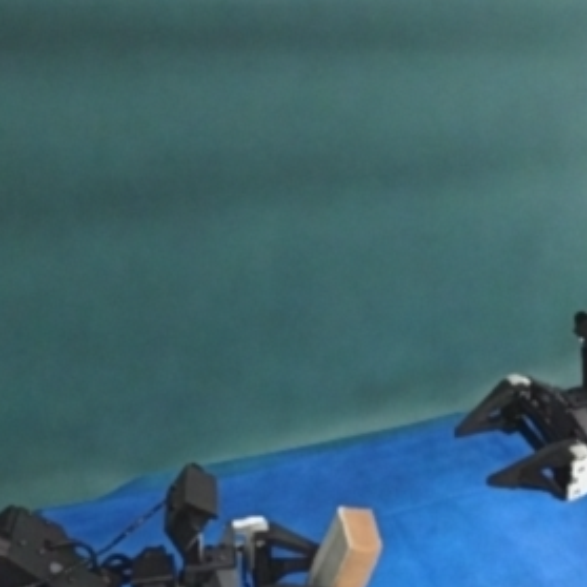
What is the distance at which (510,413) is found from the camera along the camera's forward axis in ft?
2.106

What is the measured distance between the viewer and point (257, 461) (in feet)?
3.302

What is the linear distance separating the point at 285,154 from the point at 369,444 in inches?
18.06

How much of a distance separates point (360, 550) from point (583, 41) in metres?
0.736

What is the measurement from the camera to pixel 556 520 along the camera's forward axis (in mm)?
815

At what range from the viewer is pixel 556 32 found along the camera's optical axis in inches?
33.86

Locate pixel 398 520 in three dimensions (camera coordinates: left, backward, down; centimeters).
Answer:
(-14.9, -85.4, 32.8)

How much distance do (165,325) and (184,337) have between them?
3.0cm

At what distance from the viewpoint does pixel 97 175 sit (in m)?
0.830

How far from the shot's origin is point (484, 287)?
0.999m

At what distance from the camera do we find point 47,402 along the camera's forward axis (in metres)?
0.930

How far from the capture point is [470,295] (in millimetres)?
1000

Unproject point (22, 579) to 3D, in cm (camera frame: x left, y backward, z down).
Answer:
(20.7, -50.4, 22.5)

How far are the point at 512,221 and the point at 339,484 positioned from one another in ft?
1.584

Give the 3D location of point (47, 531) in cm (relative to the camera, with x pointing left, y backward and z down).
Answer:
(19.9, -54.0, 20.0)

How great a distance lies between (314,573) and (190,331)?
43.6 centimetres

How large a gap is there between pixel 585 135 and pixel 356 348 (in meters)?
0.463

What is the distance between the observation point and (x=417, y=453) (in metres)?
0.984
